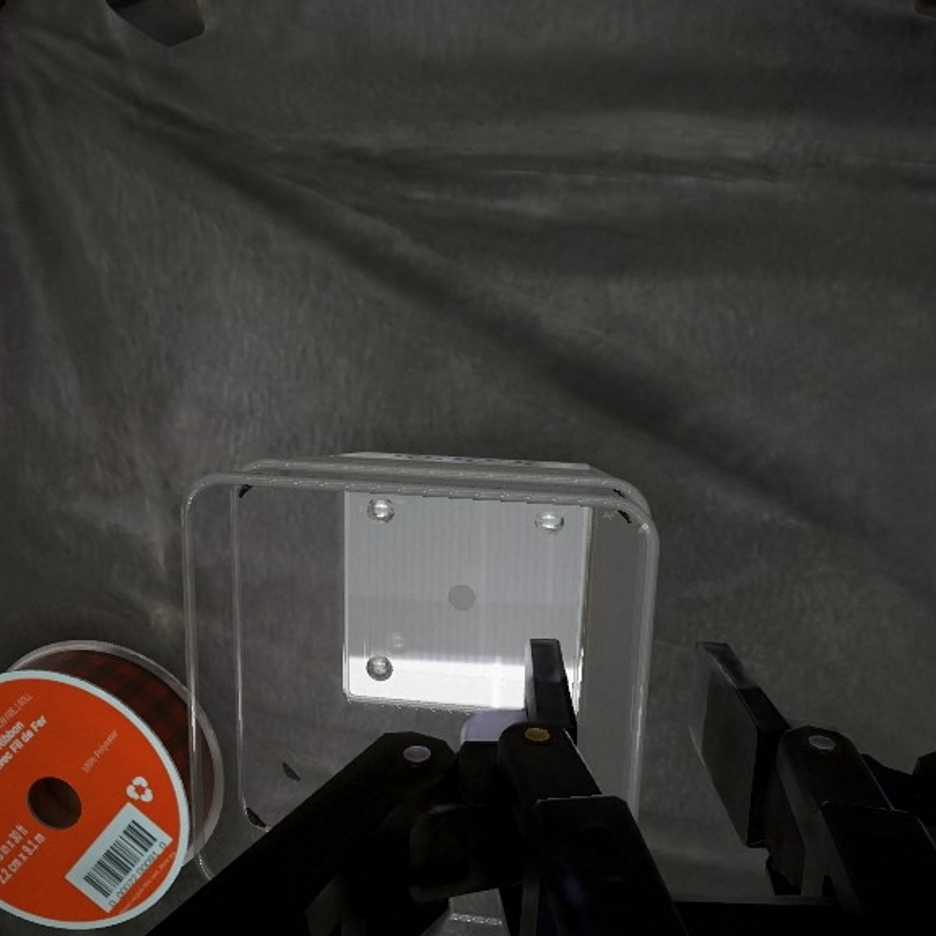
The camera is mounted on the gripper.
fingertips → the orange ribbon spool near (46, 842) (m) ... 0.231
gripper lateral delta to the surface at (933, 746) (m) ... right 0.117
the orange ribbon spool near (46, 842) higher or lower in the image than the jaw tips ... lower
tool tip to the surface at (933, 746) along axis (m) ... 0.079
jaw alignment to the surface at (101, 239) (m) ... left 0.159; up 0.104
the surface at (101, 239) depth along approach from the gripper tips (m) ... 0.111
